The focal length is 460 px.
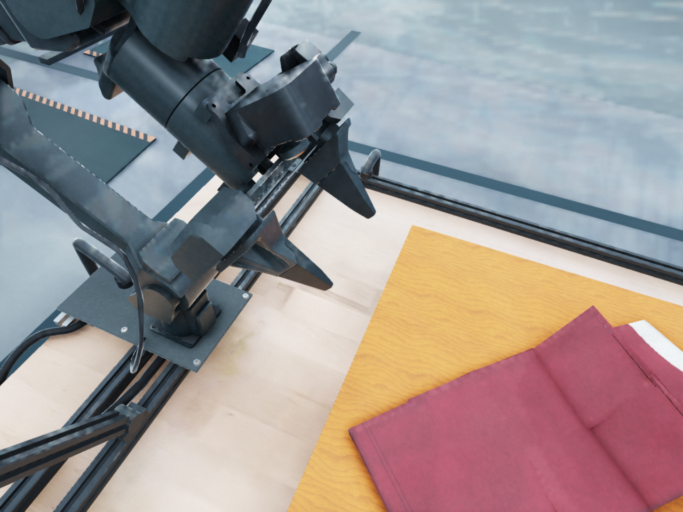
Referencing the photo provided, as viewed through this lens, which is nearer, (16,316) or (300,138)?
(300,138)

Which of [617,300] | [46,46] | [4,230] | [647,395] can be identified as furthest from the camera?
[4,230]

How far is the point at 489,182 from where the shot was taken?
204.5 centimetres

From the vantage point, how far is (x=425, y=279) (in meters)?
0.569

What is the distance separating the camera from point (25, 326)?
1.445m

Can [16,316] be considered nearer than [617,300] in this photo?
No

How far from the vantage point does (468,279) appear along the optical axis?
57.2cm

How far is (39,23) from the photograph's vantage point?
27.4 centimetres

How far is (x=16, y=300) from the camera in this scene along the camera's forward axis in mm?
1510

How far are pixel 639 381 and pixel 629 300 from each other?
17.3cm

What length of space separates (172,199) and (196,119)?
5.577 feet

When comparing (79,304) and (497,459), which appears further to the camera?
(79,304)

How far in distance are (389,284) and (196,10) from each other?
0.386m

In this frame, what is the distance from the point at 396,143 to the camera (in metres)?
2.224

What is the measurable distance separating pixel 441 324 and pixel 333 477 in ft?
0.681

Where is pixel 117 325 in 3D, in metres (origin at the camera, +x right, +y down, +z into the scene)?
(-0.279, 0.087, 0.569)

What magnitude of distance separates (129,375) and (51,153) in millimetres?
264

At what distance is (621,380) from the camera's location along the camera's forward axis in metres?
0.430

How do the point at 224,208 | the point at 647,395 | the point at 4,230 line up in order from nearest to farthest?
the point at 224,208 → the point at 647,395 → the point at 4,230

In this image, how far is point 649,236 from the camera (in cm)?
185.7

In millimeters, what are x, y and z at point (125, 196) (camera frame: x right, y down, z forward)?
(-888, -245, 1878)

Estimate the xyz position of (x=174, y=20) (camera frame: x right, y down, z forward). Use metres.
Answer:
(-0.090, -0.127, 0.246)

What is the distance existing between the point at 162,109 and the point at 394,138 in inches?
80.71
